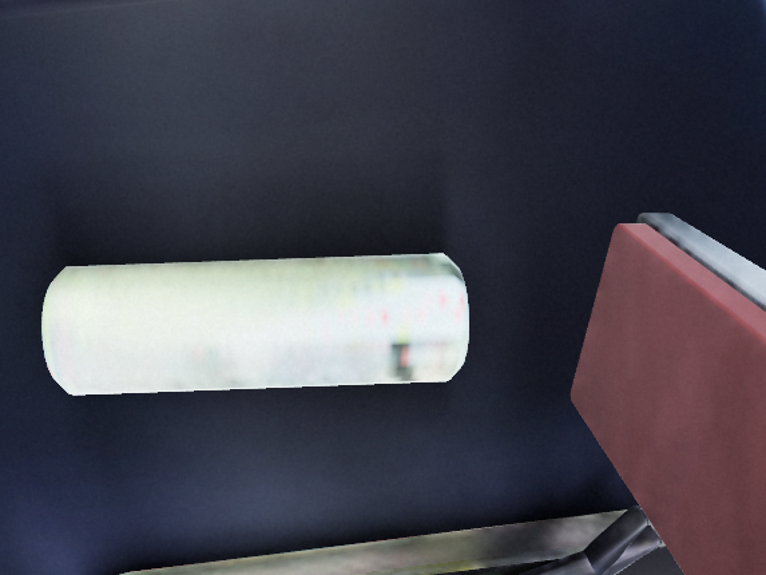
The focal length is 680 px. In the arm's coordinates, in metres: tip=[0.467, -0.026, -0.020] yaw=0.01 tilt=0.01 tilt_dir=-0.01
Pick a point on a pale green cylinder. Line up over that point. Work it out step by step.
Pale green cylinder: pixel (361, 328)
Going straight down, the gripper lands at: (272, 200)
Offset right in the image ≈ 0.013 m
Offset up in the image ≈ -0.012 m
Image right, in the arm's axes = (cos(yaw), sin(yaw)) = (cos(0.01), sin(0.01)) = (1.000, 0.010)
Image up, in the arm's axes = (-sin(yaw), cos(yaw)) = (-0.010, 1.000)
Move = offset right × image right + offset up × image up = 0.013 × (1.000, 0.010) + (-0.012) × (-0.010, 1.000) = (0.013, -0.012) m
Goal = tip + move = (0.467, -0.026) + (0.013, -0.012) = (0.480, -0.038) m
Length of the move = √(0.013² + (-0.012)²) = 0.018 m
Already lined up (within 0.02 m)? 0.018 < 0.02, so yes
